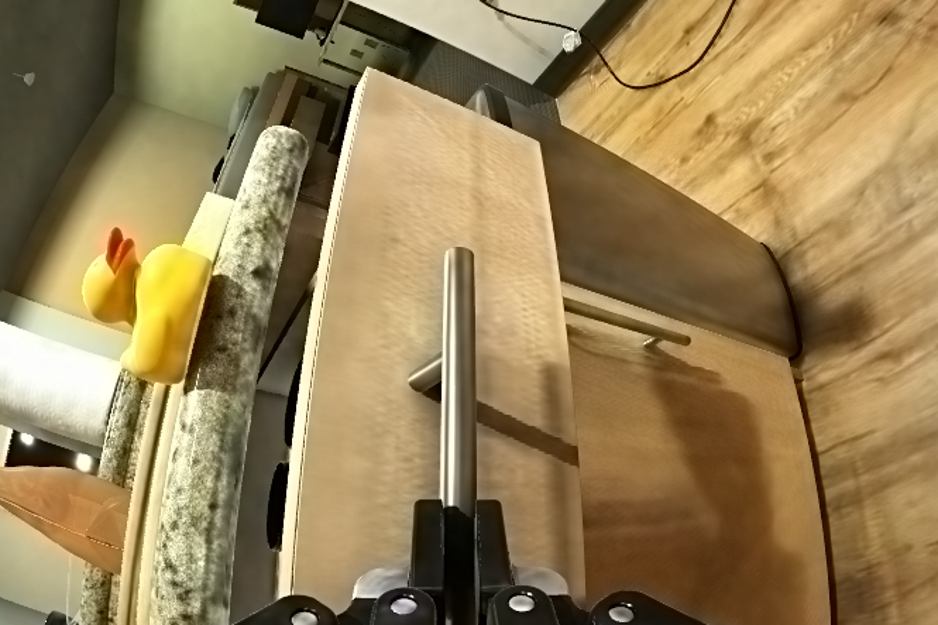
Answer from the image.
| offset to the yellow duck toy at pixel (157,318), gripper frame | Left: 13.7 centimeters / up: 3.8 centimeters / forward: 8.4 centimeters. |
